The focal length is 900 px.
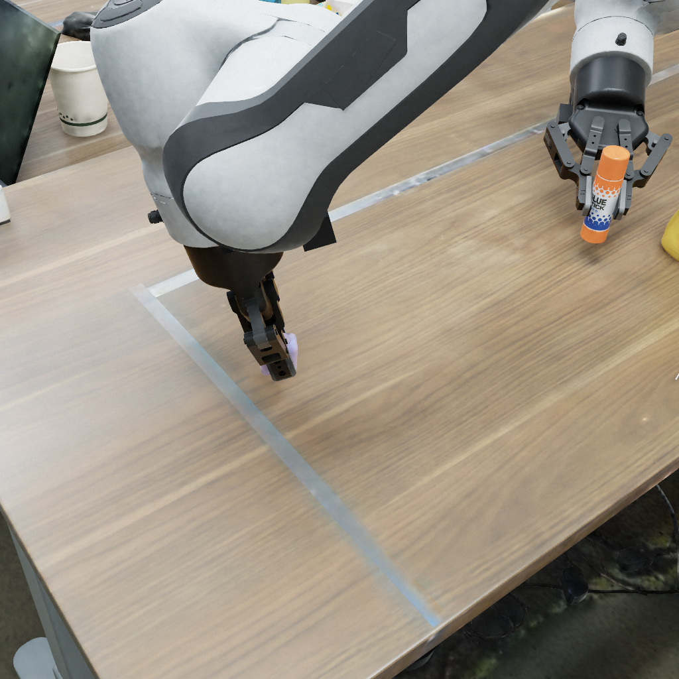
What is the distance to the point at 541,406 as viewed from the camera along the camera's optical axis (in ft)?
2.73

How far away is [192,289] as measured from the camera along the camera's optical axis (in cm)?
93.8

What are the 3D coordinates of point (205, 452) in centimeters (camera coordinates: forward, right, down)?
(77.7, -11.5, 9.8)

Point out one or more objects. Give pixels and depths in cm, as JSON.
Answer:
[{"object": "glue stick", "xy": [597, 228], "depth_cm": 94.5}]

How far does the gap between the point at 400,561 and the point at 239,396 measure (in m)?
0.22

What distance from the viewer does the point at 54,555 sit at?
27.42 inches

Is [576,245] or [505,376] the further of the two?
[576,245]

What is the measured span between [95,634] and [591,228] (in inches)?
24.68

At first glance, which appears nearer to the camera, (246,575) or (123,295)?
(246,575)

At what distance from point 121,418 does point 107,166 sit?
42.5 centimetres

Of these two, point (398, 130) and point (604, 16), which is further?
point (604, 16)

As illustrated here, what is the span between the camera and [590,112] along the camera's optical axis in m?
0.96

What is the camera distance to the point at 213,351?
87.0 centimetres

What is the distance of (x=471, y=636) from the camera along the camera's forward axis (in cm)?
161.0

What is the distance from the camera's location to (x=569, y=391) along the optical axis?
84.7 centimetres

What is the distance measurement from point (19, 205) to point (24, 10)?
266 millimetres

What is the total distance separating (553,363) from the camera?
2.868 ft

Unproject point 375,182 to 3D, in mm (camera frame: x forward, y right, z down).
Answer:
(1099, 44, -192)
